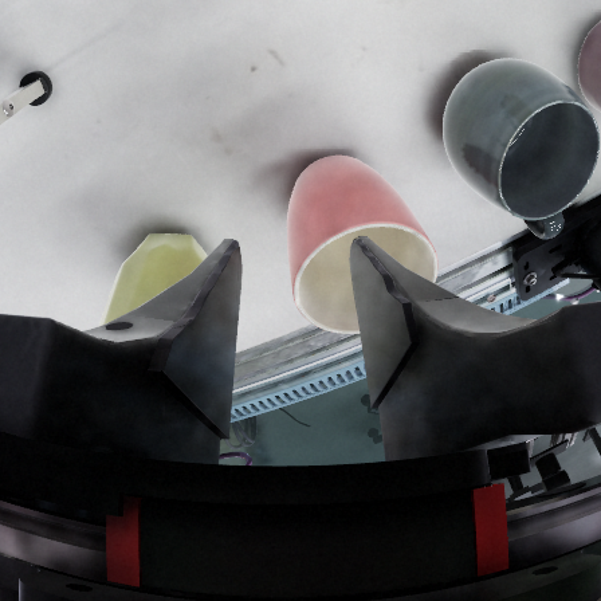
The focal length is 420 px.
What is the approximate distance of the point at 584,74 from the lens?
0.240 meters

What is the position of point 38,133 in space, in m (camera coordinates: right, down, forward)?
(-0.186, -0.110, 0.241)

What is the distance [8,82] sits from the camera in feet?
0.691

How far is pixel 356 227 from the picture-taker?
8.01 inches

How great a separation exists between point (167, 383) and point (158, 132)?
237 mm

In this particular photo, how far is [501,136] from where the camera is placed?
0.657 feet

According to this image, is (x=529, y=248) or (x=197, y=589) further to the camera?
(x=529, y=248)

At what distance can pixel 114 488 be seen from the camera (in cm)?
2.9

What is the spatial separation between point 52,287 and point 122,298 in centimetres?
14.7

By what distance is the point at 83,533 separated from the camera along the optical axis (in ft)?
0.109

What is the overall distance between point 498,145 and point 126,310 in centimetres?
23.0

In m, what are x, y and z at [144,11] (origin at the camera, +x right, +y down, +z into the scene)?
(-0.095, -0.170, 0.199)

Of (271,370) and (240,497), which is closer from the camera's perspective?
(240,497)

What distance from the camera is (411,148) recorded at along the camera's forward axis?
28.8cm

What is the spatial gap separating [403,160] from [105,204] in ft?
0.743

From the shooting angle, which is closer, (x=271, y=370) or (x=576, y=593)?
(x=576, y=593)

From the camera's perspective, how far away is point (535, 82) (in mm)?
191
